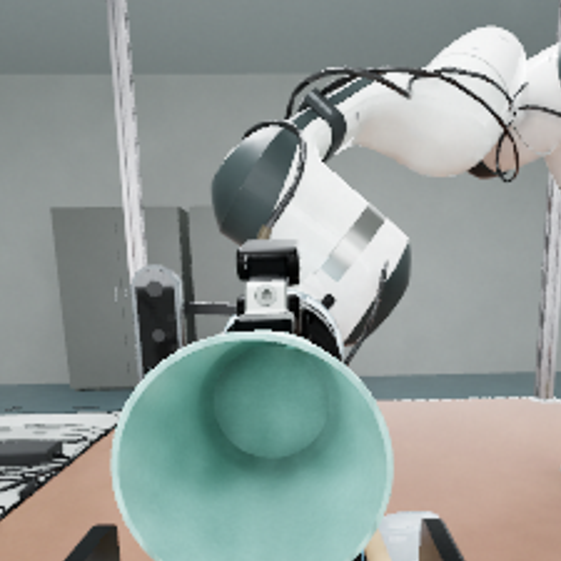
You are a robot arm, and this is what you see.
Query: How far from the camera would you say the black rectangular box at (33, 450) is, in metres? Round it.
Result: 1.04 m.
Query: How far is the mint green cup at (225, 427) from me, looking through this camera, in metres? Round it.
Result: 0.21 m.
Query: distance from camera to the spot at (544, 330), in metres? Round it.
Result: 1.37 m.
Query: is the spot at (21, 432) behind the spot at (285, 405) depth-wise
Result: Yes.
